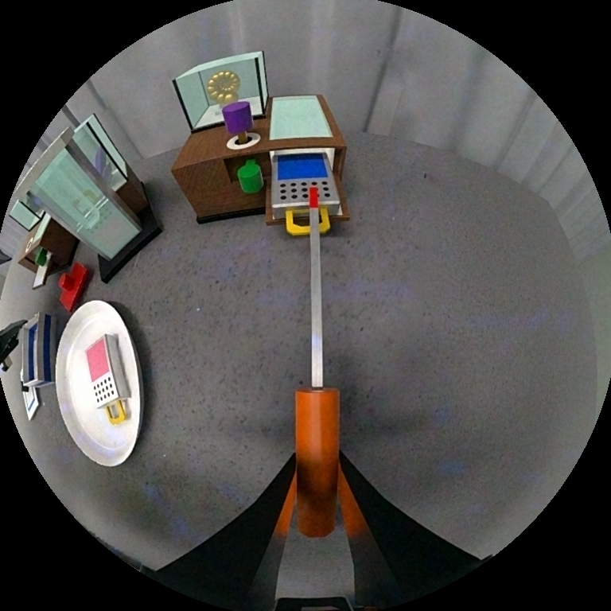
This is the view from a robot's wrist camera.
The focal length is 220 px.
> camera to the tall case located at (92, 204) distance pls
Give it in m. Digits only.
0.124
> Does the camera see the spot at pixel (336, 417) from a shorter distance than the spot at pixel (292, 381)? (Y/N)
Y
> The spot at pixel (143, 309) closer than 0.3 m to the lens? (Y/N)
Y
